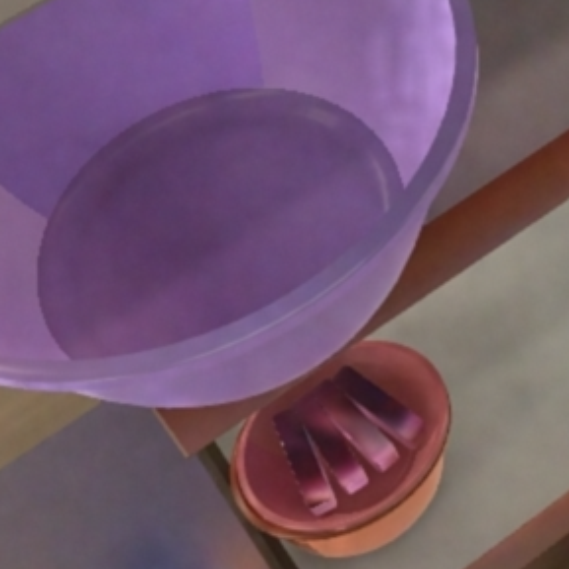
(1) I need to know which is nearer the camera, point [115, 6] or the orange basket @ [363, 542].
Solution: Point [115, 6]
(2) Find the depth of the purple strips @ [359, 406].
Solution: 92.9 centimetres
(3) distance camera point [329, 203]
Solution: 58.8 centimetres
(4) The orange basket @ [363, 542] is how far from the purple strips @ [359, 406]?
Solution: 13.1 centimetres
